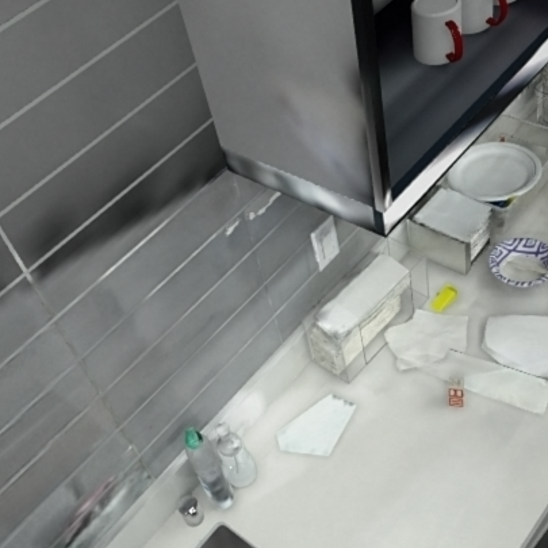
From the viewpoint of this photo, the mug located at (436,45) is 1.31 m away.
The estimated depth of the white paper plate located at (501,171) from the camera is 1.95 m.
The range from the camera to the blue patterned paper bowl located at (513,252) is 1.88 m.
